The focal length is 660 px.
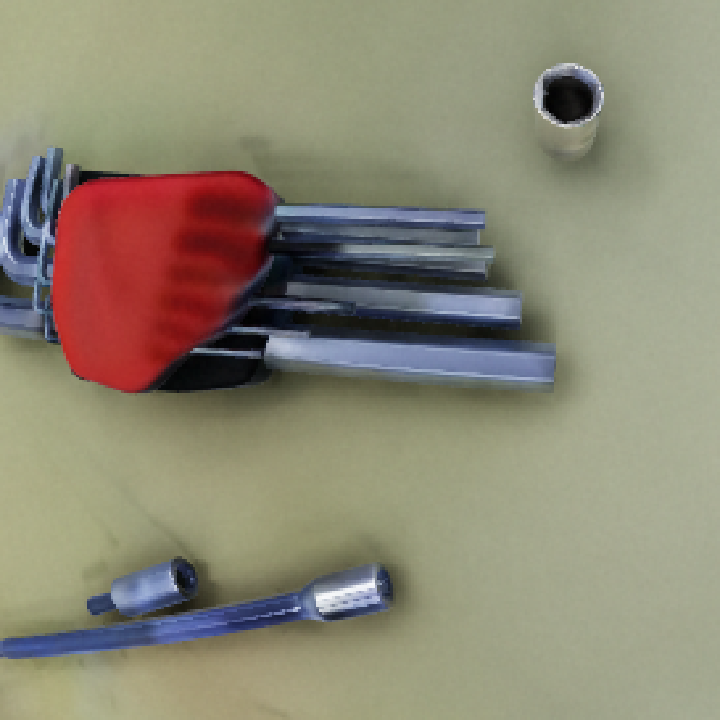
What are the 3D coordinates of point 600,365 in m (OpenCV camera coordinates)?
(0.055, 0.002, 0.144)

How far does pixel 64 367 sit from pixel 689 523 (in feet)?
0.573

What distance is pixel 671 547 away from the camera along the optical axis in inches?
5.46

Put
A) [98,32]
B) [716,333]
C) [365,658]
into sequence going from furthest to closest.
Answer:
1. [98,32]
2. [365,658]
3. [716,333]

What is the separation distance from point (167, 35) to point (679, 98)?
0.484ft

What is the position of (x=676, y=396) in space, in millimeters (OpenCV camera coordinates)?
(72, 10, 139)

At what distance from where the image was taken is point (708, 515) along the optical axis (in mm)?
136

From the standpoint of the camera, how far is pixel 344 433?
16.0cm

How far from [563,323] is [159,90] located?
132 millimetres

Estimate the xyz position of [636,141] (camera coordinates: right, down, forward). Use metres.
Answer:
(0.065, -0.052, 0.141)

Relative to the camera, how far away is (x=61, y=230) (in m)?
0.156

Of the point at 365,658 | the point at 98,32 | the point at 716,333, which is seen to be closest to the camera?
the point at 716,333

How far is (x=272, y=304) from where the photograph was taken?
144 mm

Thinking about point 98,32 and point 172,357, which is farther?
point 98,32

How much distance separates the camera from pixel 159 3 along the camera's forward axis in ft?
0.589

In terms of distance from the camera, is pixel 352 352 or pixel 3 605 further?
pixel 3 605

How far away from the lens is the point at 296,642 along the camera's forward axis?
165mm

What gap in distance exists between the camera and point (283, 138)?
0.166 m

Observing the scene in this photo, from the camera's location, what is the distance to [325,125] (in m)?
0.163

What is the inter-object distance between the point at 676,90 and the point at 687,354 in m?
0.066

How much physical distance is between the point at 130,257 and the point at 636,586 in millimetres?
142

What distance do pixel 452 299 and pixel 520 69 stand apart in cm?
6.2

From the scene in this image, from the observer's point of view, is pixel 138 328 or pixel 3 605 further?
pixel 3 605
